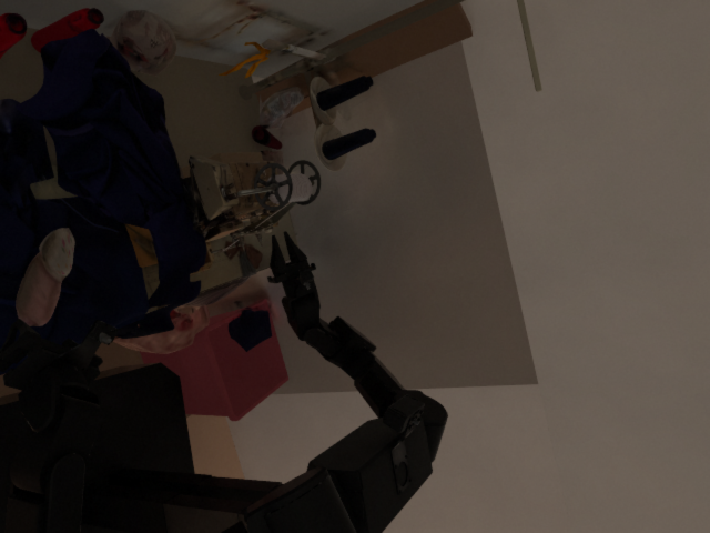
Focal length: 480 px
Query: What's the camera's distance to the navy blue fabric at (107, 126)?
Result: 85.0 cm
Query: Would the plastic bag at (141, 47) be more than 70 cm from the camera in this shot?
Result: yes
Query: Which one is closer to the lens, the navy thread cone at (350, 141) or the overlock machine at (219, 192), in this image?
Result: the overlock machine
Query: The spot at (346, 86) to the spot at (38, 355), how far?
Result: 86.4 cm
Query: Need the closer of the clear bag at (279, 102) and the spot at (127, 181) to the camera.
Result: the spot at (127, 181)
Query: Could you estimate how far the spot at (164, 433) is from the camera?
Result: 148.2 cm
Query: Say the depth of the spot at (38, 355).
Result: 63.4 cm
